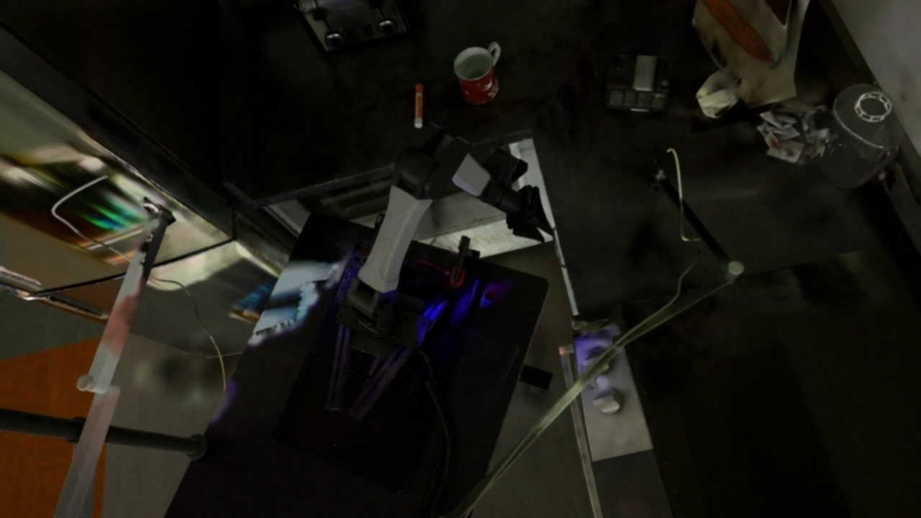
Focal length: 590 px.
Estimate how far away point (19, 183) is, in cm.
104.5
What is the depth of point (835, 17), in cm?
120.3
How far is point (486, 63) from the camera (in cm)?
139.9
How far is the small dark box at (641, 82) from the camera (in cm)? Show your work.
Real size: about 13.0 cm
Opposite edges: (606, 80), (669, 85)
Apparent size = sqrt((669 - 606)^2 + (85 - 80)^2) = 63 px
Depth = focal length * real size / apparent size = 590 * 13.0 / 63 = 121.7 cm
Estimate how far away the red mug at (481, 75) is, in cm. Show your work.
Real size: about 12.7 cm
Opposite edges: (474, 46), (487, 101)
Apparent size = sqrt((487 - 474)^2 + (101 - 46)^2) = 57 px
Depth = focal length * real size / apparent size = 590 * 12.7 / 57 = 131.5 cm
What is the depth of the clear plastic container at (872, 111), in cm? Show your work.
Real size: about 20.3 cm
Opposite edges: (848, 189), (878, 87)
Apparent size = sqrt((878 - 848)^2 + (189 - 87)^2) = 106 px
Depth = focal length * real size / apparent size = 590 * 20.3 / 106 = 113.0 cm
